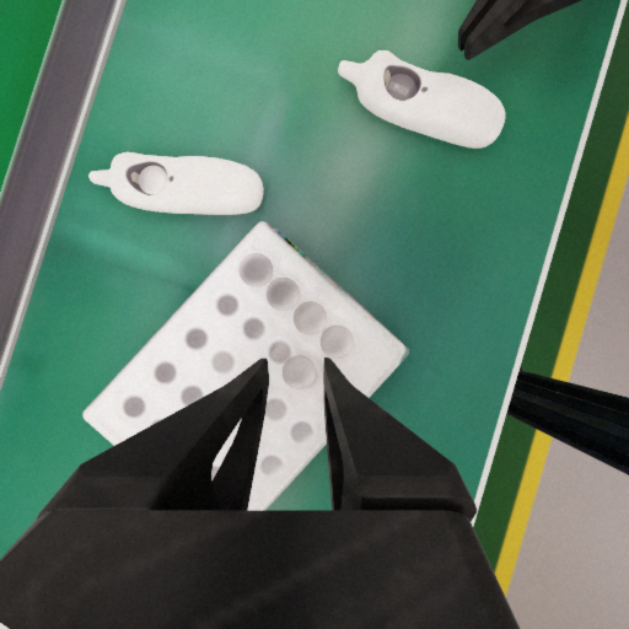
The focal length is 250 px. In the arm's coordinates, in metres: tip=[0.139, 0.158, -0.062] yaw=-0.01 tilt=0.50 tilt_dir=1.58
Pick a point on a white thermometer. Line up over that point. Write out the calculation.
White thermometer: at (434, 108)
Going straight down, the gripper lands at: (299, 359)
Gap right in the picture ≈ 0.086 m
Gap up in the picture ≈ 0.161 m
Picture right, in the arm's axes = (cos(yaw), sin(yaw)) = (cos(-0.01), sin(-0.01)) = (1.000, -0.010)
Picture up, in the arm's axes = (-sin(yaw), cos(yaw)) = (0.010, 1.000)
Move = gap right × picture right + gap up × picture up = 0.086 × (1.000, -0.010) + 0.161 × (0.010, 1.000) = (0.088, 0.160) m
Goal = tip + move = (0.139, 0.158) + (0.088, 0.160) = (0.227, 0.318) m
Distance to move = √(0.088² + 0.160²) = 0.183 m
Lined up before the move (within 0.02 m)? 0.183 ≥ 0.02, so no
